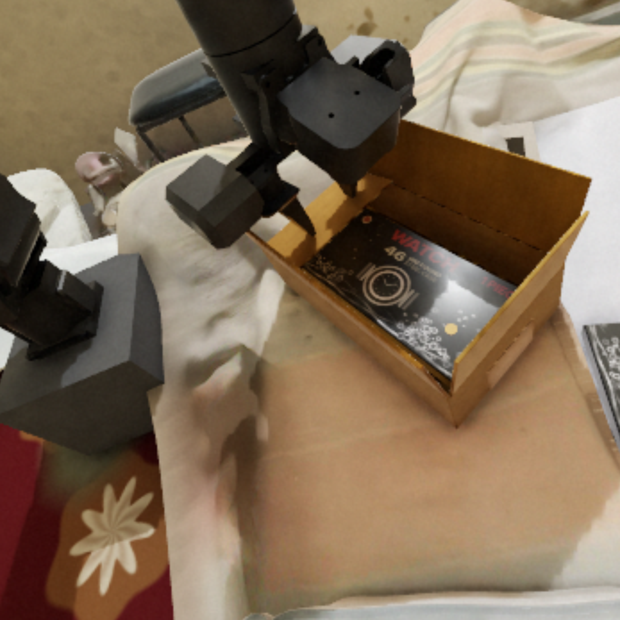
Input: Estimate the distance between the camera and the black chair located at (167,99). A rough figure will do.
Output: 102 centimeters
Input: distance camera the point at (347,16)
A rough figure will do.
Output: 123 centimeters
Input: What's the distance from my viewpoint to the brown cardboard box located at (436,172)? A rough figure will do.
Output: 29 centimeters
